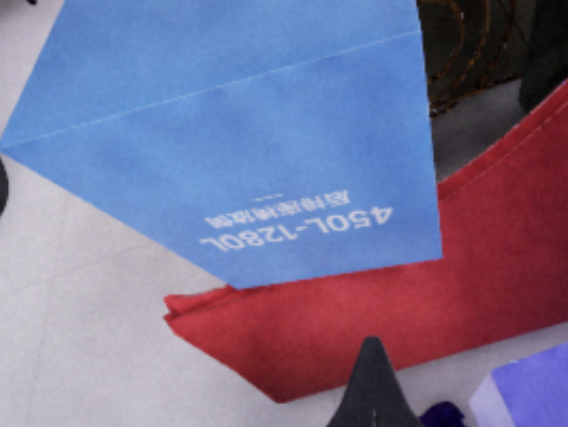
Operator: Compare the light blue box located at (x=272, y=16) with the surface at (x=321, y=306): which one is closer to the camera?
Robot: the light blue box located at (x=272, y=16)
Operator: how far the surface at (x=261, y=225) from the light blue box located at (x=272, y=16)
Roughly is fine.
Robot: approximately 18 centimeters
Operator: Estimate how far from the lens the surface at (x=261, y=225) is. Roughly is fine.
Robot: approximately 37 centimeters
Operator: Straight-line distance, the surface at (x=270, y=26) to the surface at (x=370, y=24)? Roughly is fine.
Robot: approximately 7 centimeters
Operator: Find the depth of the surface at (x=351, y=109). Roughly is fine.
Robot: approximately 24 centimeters
